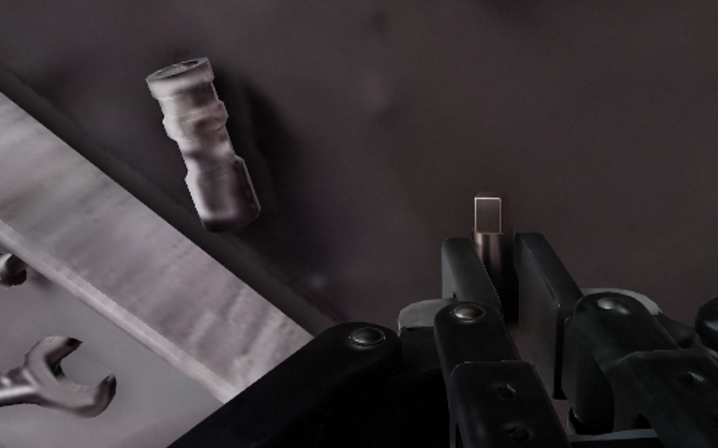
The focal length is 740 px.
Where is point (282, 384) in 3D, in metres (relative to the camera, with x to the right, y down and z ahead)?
(-0.011, 0.024, 0.109)

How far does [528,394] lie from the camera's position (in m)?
0.095

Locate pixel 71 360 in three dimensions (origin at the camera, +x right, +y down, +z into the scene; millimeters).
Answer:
(-99, 47, 254)

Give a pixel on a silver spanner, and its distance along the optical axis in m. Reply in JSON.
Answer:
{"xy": [87, 401], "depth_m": 0.255}

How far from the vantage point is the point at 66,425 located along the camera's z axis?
0.268 m

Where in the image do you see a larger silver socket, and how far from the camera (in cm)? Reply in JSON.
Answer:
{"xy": [211, 176], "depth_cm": 19.8}

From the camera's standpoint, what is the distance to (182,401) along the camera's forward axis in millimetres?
254

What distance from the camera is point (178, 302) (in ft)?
0.651

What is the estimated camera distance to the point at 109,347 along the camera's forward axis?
24.8 centimetres

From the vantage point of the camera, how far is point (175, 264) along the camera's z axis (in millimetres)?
210

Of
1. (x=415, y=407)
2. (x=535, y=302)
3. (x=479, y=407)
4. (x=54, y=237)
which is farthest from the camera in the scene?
(x=54, y=237)

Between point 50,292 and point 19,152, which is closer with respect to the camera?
point 19,152

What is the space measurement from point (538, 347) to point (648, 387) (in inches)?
2.10

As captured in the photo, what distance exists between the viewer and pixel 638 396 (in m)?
0.100

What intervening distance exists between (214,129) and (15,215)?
0.176ft

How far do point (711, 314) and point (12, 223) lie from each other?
0.153 m

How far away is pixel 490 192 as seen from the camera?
165 millimetres

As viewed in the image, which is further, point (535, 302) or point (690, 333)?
point (535, 302)

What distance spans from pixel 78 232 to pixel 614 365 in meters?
0.139
